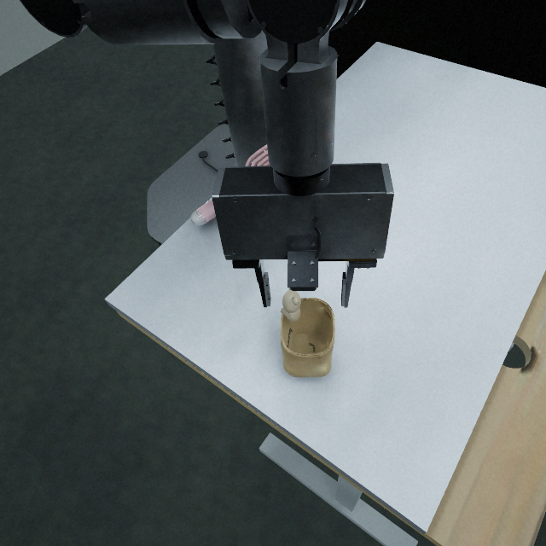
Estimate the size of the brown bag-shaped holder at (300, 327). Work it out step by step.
Physical size ≈ 9.5 cm
Edges: (307, 297), (307, 376)
Size in pixels = 376 - 297 = 79 px
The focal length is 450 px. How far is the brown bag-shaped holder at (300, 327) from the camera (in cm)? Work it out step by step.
Distance from the camera = focal length * physical size / size in pixels = 450 * 9.5 / 79 = 54.1 cm
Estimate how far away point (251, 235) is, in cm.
39.4
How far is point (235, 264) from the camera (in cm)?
42.6
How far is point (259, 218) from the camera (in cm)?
37.9
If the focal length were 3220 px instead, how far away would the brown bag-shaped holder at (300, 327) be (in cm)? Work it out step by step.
Distance from the camera = focal length * physical size / size in pixels = 3220 * 9.5 / 79 = 387.2 cm
